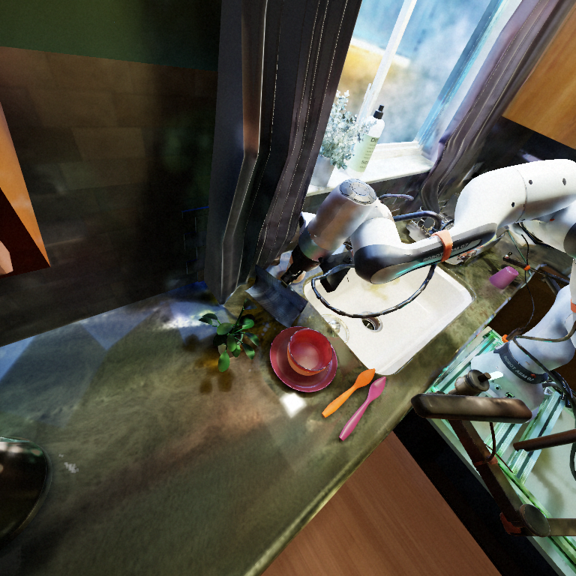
What's the z-distance of the pink utensil seen at (378,387) from the camera?
A: 1.14 metres B: 0.71 metres
B
Is the drape seen at (520,49) more than 0.45 metres from where the picture was taken?
A: Yes B: No
A
Checking: how far is the bowl seen at (305,346) from the potted plant seen at (339,127)?
A: 1.14 metres B: 0.60 metres
B
please estimate depth for the surface at (460,484)
A: 1.01 metres B: 2.01 metres
A
What's the distance from my viewpoint to the bowl seen at (305,346)?
A: 0.73 metres B: 0.48 metres
A
Of the surface at (478,367) and the potted plant seen at (339,127), which has the smaller depth?
A: the potted plant seen at (339,127) B: the surface at (478,367)
A
Of the two, the surface at (502,208) and the surface at (499,232), which one is farther back?
A: the surface at (499,232) B: the surface at (502,208)
A
